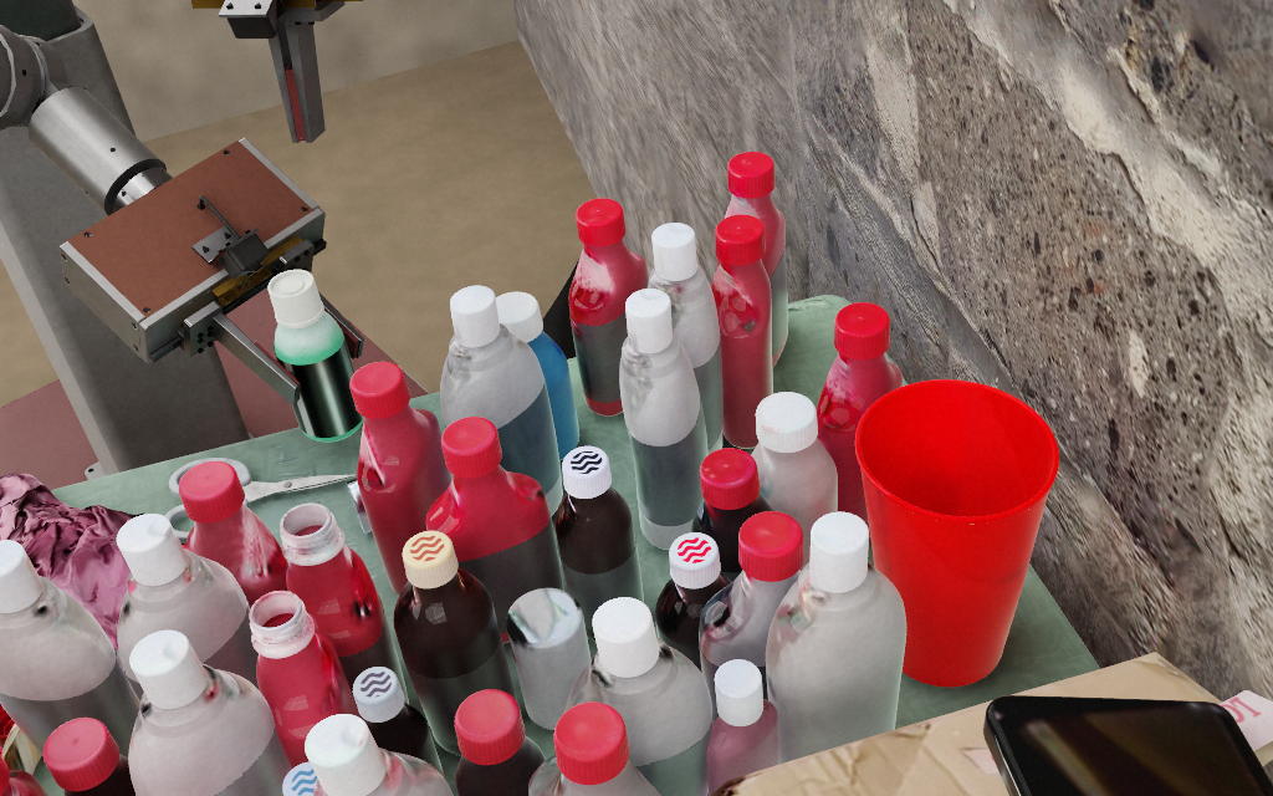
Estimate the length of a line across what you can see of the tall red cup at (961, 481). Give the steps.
Real size: about 17.0 cm
Edges: (945, 379), (993, 670)
Apparent size = sqrt((993 - 945)^2 + (670 - 379)^2) = 295 px
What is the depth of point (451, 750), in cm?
77.6
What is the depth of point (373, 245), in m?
2.467
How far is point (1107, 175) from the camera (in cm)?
69.9
